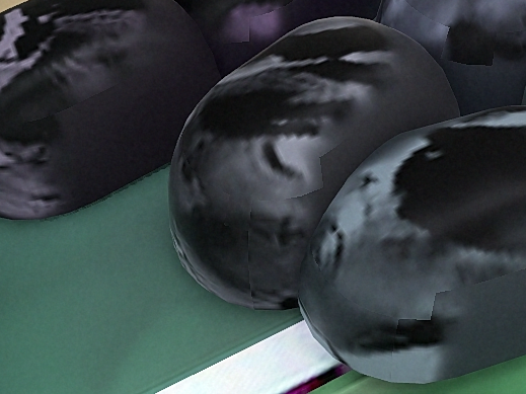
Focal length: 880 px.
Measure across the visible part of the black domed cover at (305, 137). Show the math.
Physical span ≈ 20.9 cm
Edges: (189, 274), (396, 30)
Apparent span = √((396 − 189)² + (274 − 30)²) = 320 px
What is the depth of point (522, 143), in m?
0.53
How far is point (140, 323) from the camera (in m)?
0.56
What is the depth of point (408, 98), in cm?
56.1
